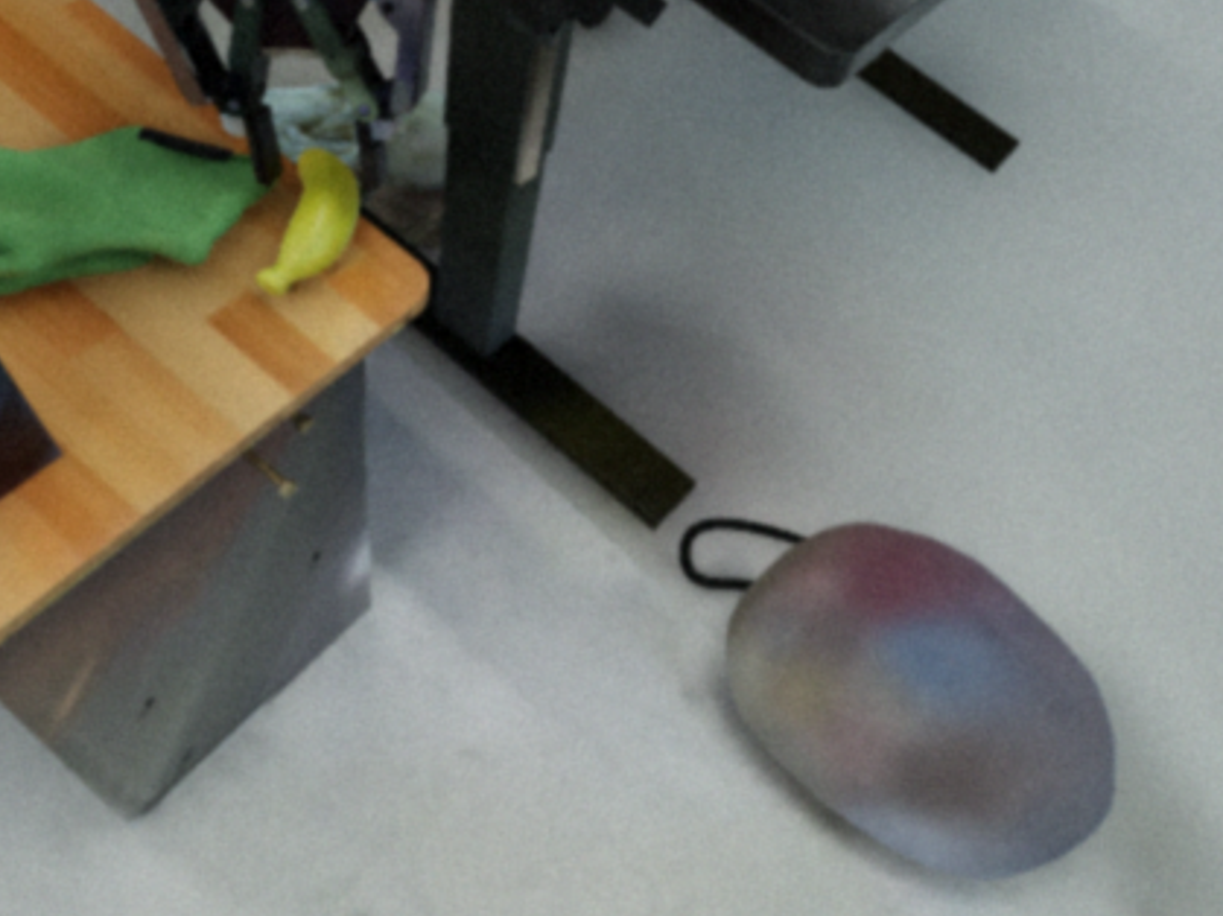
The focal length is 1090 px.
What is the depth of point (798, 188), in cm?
151.2
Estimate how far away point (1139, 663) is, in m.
1.245
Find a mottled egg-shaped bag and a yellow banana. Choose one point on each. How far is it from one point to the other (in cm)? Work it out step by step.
Mottled egg-shaped bag: at (923, 722), depth ≈ 99.2 cm
Yellow banana: at (334, 199), depth ≈ 57.9 cm
Difference in the image plane ≈ 56.9 cm
Depth difference = 99.2 − 57.9 = 41.3 cm
Distance = √(difference in the image plane² + depth difference²) = √(56.9² + 41.3²) = 70.3 cm
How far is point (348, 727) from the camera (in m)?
1.021
